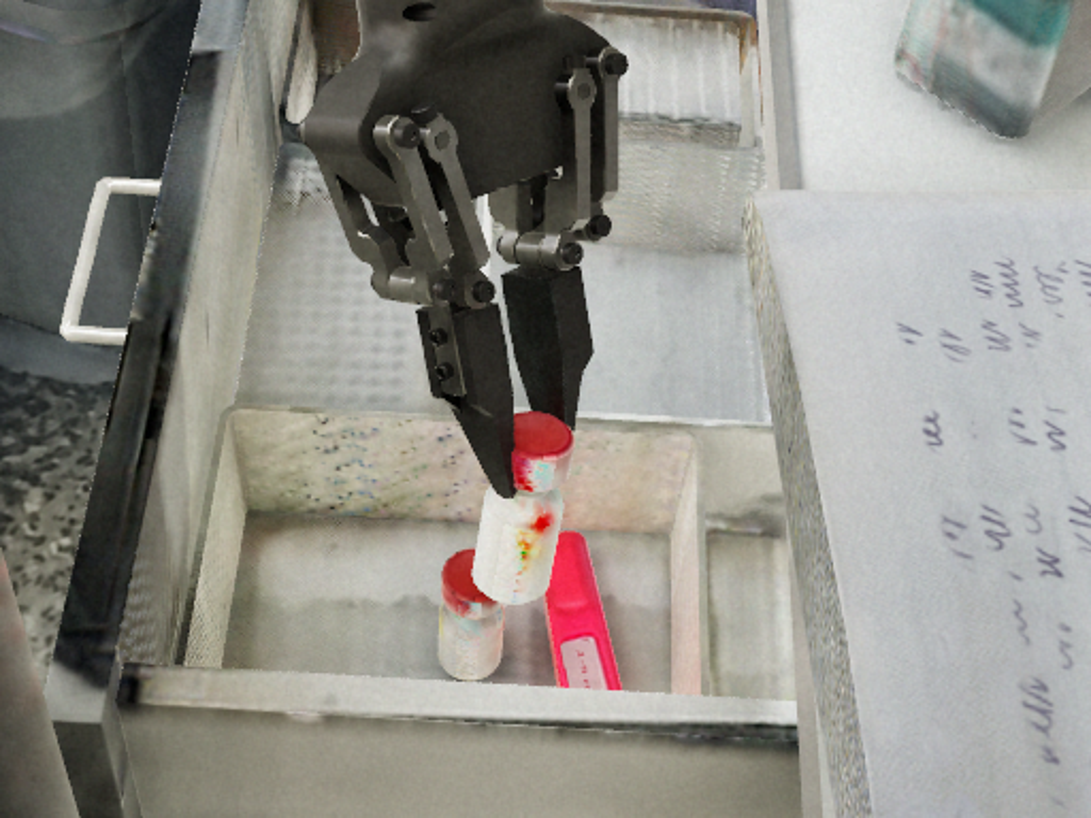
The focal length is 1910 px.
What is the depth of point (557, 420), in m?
0.552
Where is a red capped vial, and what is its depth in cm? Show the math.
Position in the image: (520, 567)
Endpoints: (477, 537), (555, 550)
Span in pixels = sqrt((555 - 477)^2 + (550 - 537)^2) = 79 px
True span: about 2.3 cm
Depth = focal length * true span / span in pixels = 1910 * 2.3 / 79 = 55.6 cm
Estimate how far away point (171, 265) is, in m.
0.650
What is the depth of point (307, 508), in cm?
74.6
